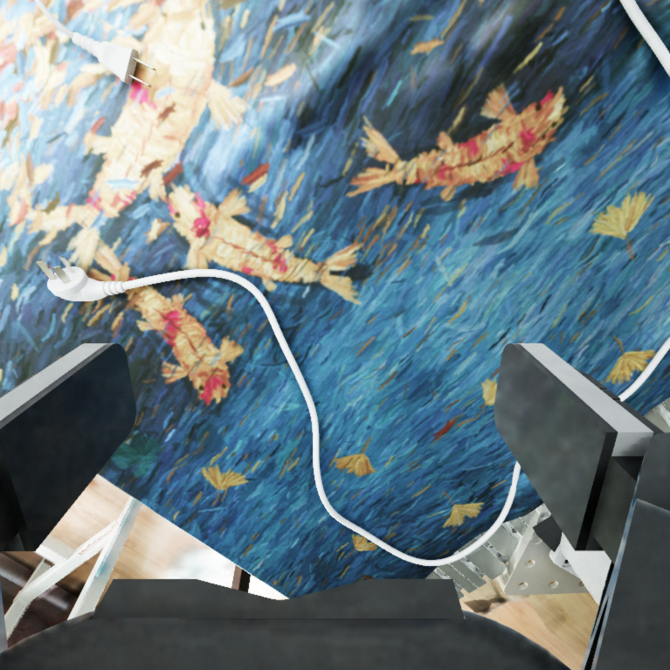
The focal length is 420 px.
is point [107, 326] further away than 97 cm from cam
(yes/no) No
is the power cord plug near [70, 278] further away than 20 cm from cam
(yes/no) Yes
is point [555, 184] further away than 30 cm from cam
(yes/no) Yes
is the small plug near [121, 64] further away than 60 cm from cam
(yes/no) No
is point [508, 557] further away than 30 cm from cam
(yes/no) Yes
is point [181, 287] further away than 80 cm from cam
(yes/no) No
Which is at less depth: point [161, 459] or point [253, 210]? Point [253, 210]
